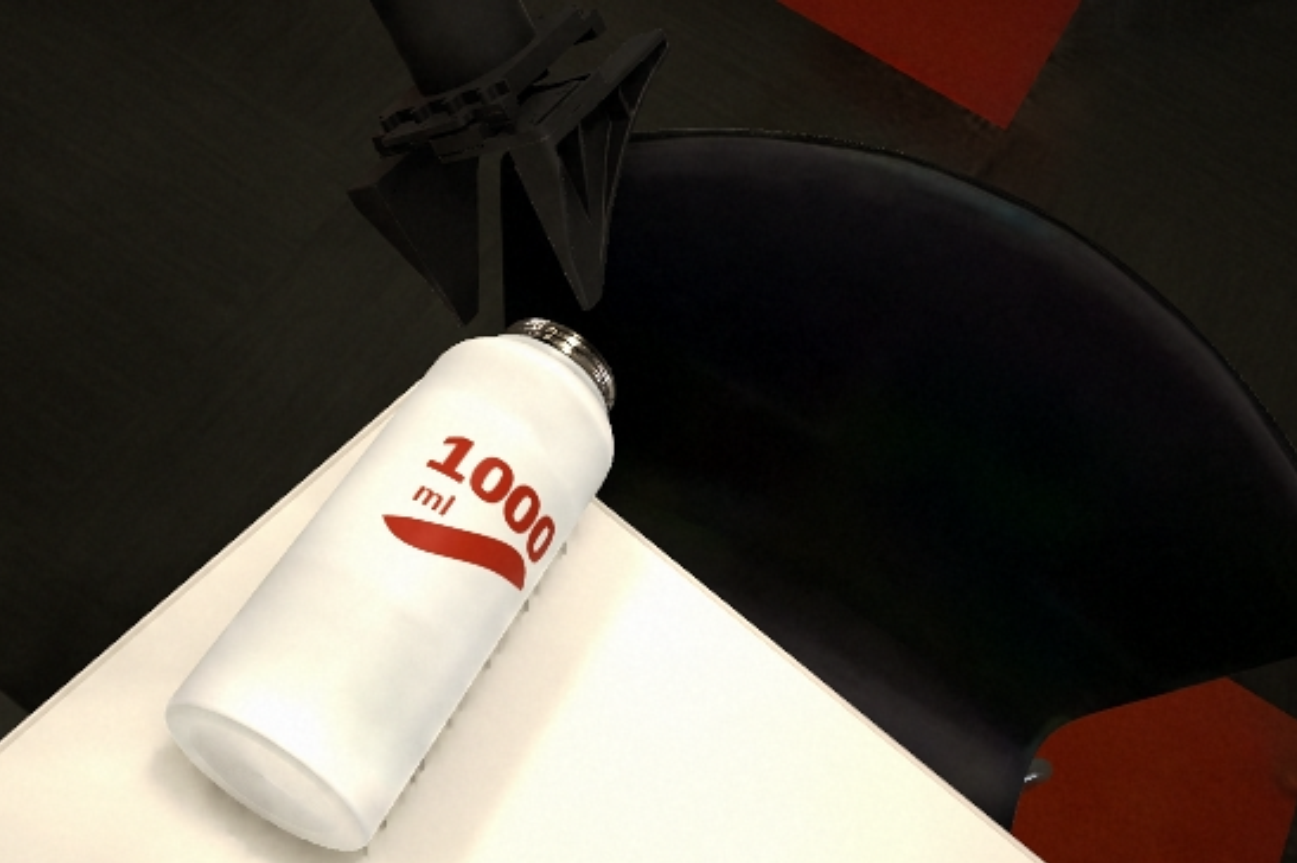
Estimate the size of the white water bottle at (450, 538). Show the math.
True span ~ 23.8 cm
Endpoints: (243, 803), (597, 352)
Apparent span = sqrt((597 - 243)**2 + (803 - 352)**2) = 573 px
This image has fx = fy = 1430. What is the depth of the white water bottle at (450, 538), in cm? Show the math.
Depth = focal length * true span / apparent span = 1430 * 23.8 / 573 = 59.4 cm
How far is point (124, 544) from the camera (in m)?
1.390
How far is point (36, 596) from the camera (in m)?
1.346
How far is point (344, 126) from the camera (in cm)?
171.3
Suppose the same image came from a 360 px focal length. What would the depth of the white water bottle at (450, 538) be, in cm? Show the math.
Depth = focal length * true span / apparent span = 360 * 23.8 / 573 = 15.0 cm
